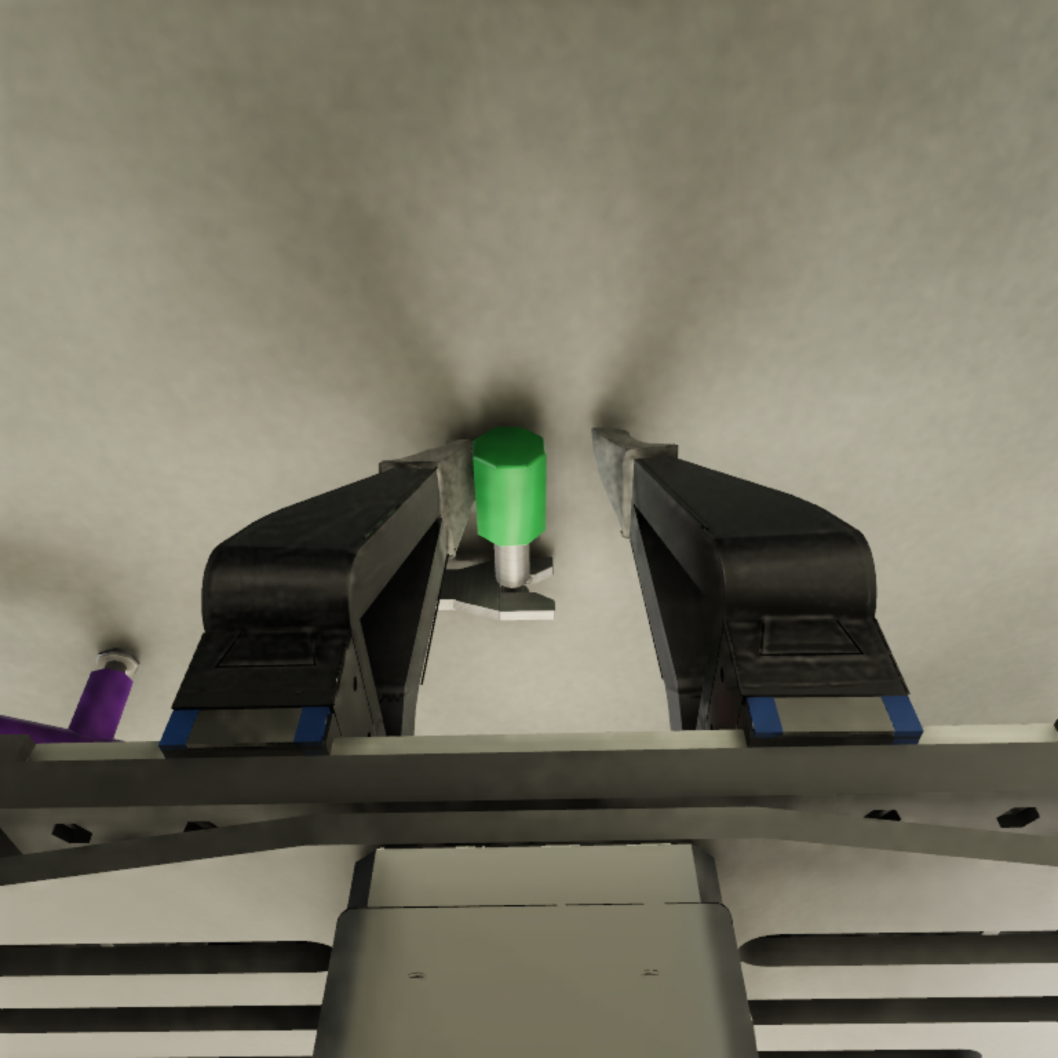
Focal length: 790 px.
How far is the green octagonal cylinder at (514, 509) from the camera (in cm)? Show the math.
Real size ≈ 1.5 cm
Endpoints: (476, 509), (545, 509)
Apparent size = 545 − 476 = 69 px
Distance = focal length × real size / apparent size = 790 × 1.5 / 69 = 17.2 cm
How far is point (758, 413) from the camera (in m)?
0.173
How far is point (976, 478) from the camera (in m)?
0.191
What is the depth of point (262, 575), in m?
0.102
